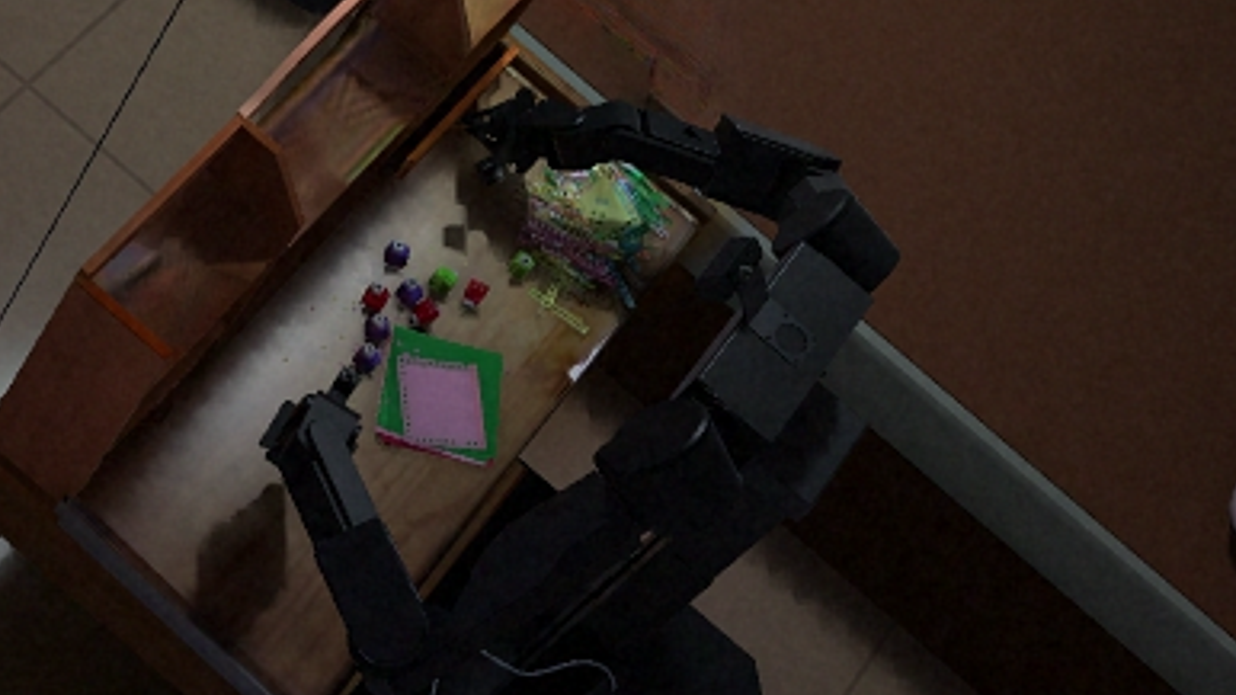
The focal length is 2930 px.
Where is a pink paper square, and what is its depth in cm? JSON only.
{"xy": [437, 405], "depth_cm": 370.4}
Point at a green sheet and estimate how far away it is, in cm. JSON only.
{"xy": [491, 395], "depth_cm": 374.7}
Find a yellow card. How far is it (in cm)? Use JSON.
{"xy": [600, 200], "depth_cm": 393.9}
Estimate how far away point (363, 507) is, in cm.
326.5
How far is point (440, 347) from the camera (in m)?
3.752
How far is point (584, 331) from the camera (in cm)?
386.2
